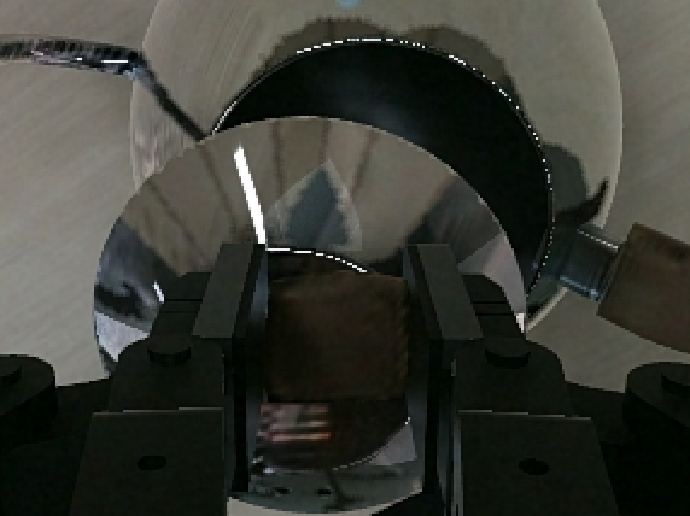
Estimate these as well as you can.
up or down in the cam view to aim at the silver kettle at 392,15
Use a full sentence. In the wrist camera image, pointing straight at the silver kettle at 392,15 requires the gripper to move up.
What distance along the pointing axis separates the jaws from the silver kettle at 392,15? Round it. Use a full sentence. Only counting the approach direction, the silver kettle at 392,15 is forward of the fingertip plane by 0.08 meters.
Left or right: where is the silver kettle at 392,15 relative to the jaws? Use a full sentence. Relative to the end effector, the silver kettle at 392,15 falls on the right.
